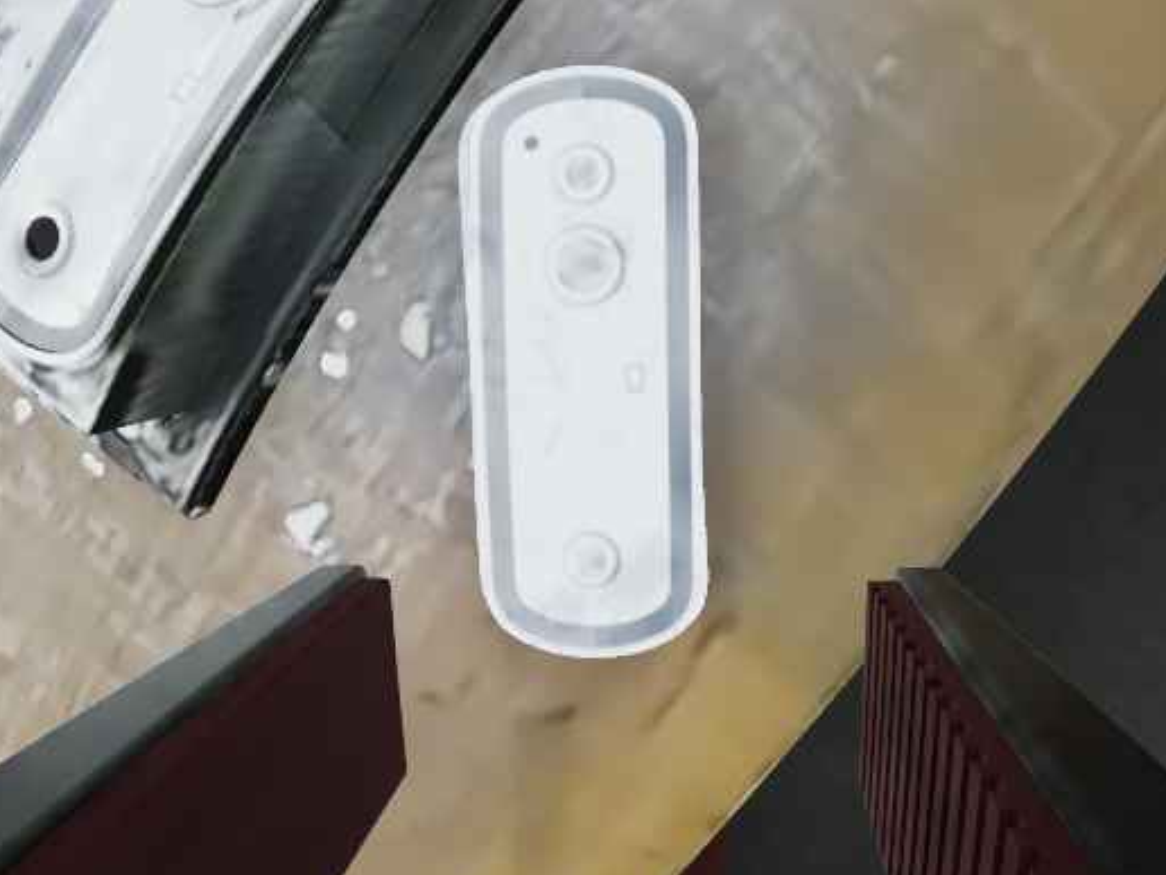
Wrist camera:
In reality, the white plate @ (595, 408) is 0.037 m wide.
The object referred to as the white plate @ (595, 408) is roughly 0.099 m long.
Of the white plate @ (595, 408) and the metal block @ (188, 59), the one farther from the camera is the white plate.
